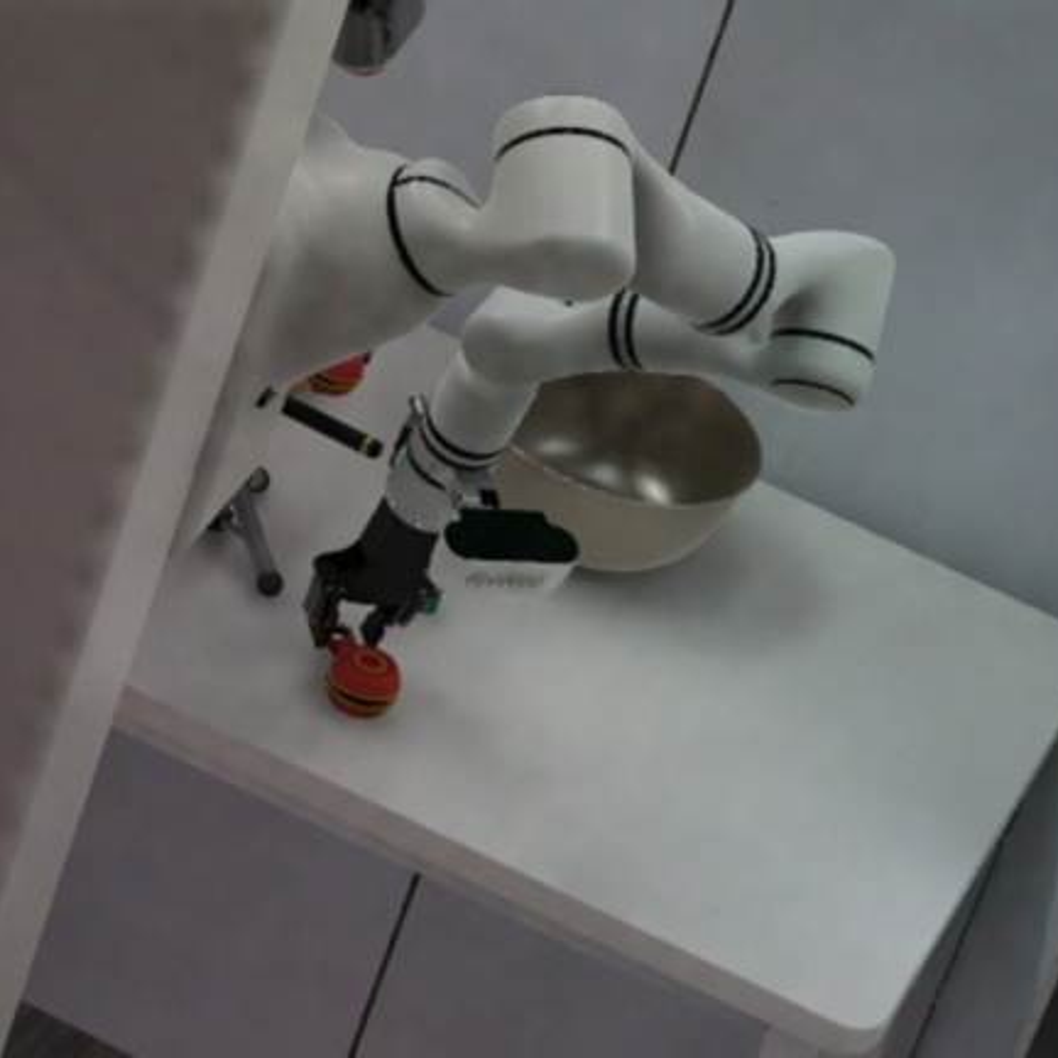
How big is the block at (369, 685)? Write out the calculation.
Actual span ≈ 5.1 cm
Edges: (333, 661), (394, 703)
Span in the image = sqrt((394 - 333)^2 + (703 - 661)^2) = 74 px
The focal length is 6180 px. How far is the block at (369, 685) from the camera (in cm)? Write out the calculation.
Distance = focal length * actual span / span in the image = 6180 * 5.1 / 74 = 425.9 cm
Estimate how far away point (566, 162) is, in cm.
362.8
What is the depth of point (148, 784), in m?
4.856
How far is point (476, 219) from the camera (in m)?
3.660
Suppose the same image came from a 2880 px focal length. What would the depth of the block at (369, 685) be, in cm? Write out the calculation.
Distance = focal length * actual span / span in the image = 2880 * 5.1 / 74 = 198.5 cm
